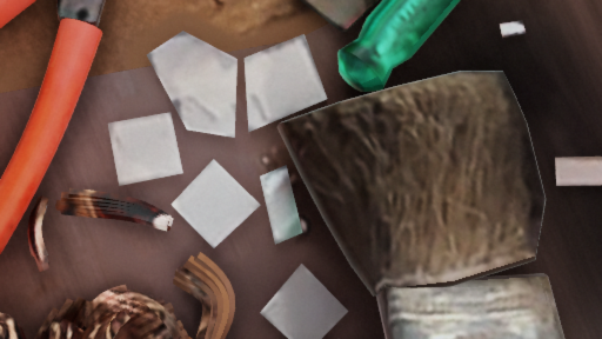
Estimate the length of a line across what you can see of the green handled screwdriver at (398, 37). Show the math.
Actual size ≈ 1.8 cm
Edge pixels: (370, 13), (416, 52)
Size in pixels = sqrt((416 - 370)^2 + (52 - 13)^2) = 60 px
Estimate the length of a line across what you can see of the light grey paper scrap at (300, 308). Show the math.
Actual size ≈ 1.9 cm
Edge pixels: (281, 288), (326, 334)
Size in pixels = sqrt((326 - 281)^2 + (334 - 288)^2) = 64 px
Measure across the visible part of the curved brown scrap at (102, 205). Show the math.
Actual size ≈ 3.3 cm
Edge pixels: (61, 199), (171, 216)
Size in pixels = sqrt((171 - 61)^2 + (216 - 199)^2) = 111 px
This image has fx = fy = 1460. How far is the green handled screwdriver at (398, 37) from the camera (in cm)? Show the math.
Depth = focal length * actual size / size in pixels = 1460 * 1.8 / 60 = 43.8 cm
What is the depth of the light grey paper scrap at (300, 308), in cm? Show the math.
Depth = focal length * actual size / size in pixels = 1460 * 1.9 / 64 = 43.3 cm
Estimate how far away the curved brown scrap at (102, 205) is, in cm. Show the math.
Depth = focal length * actual size / size in pixels = 1460 * 3.3 / 111 = 43.4 cm
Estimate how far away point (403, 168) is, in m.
0.422
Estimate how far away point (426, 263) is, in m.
0.409
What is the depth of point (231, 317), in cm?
43.0
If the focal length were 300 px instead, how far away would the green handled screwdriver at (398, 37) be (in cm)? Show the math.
Depth = focal length * actual size / size in pixels = 300 * 1.8 / 60 = 9.0 cm
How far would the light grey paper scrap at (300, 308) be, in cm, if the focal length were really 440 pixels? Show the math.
Depth = focal length * actual size / size in pixels = 440 * 1.9 / 64 = 13.1 cm
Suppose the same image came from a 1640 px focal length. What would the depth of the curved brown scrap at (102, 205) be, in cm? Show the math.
Depth = focal length * actual size / size in pixels = 1640 * 3.3 / 111 = 48.8 cm
